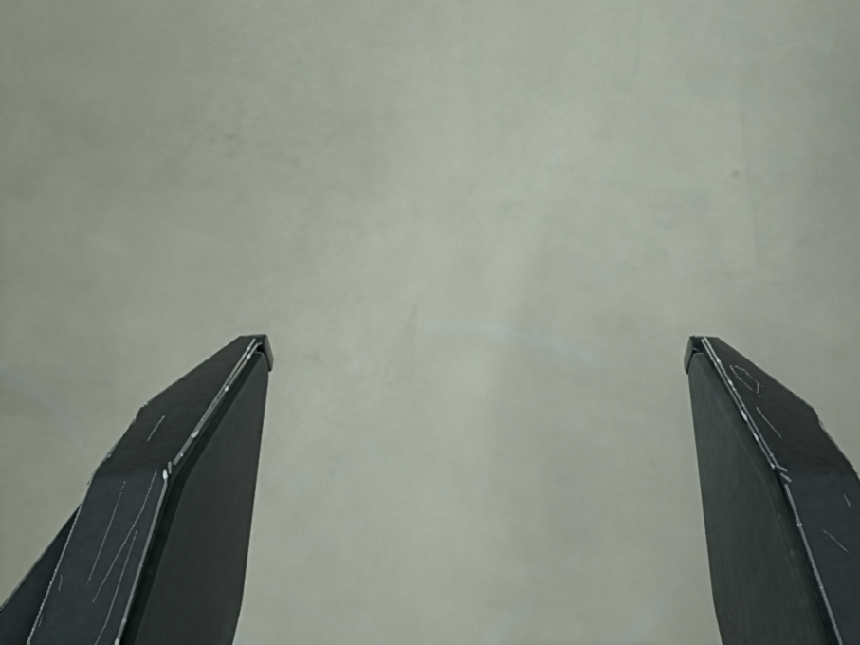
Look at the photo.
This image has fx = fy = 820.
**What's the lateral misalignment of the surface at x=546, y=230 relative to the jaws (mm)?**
16 mm right

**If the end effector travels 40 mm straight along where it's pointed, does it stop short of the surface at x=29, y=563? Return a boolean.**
false

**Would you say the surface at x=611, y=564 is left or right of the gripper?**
right

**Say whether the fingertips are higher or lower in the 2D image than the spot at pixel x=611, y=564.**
higher

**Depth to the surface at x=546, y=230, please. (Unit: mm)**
201 mm

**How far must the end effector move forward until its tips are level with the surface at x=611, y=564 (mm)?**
18 mm

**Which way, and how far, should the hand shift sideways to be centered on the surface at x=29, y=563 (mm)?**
105 mm left

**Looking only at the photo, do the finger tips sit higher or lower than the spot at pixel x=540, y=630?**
higher

